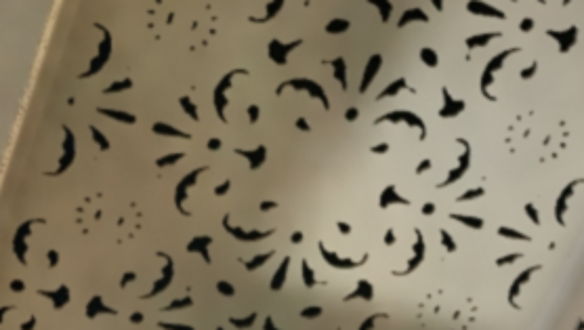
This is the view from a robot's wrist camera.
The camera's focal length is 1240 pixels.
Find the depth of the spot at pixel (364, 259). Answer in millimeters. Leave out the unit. 332
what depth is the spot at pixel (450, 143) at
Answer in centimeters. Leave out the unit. 32.2
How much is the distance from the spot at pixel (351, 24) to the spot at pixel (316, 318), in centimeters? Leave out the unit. 8.2
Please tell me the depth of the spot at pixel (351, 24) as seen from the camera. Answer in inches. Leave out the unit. 12.0
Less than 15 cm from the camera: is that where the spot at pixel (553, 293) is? no
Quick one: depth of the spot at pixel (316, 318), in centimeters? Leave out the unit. 33.5
